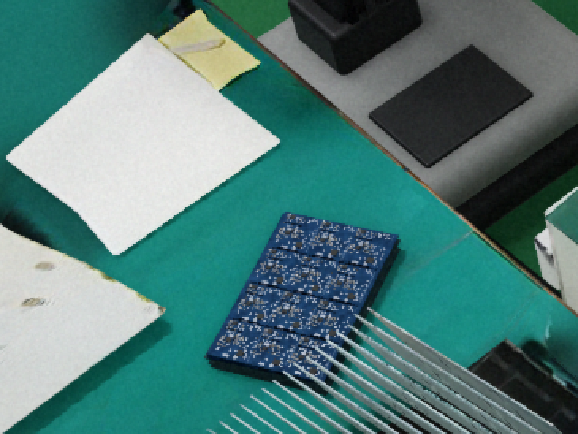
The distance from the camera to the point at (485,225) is 3.17 m.
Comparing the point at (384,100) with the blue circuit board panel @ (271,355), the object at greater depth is the point at (384,100).
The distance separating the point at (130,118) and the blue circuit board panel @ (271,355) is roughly 0.43 m.
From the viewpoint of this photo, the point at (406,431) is 2.09 m away.
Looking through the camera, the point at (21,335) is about 2.29 m away.
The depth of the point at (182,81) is 2.52 m.
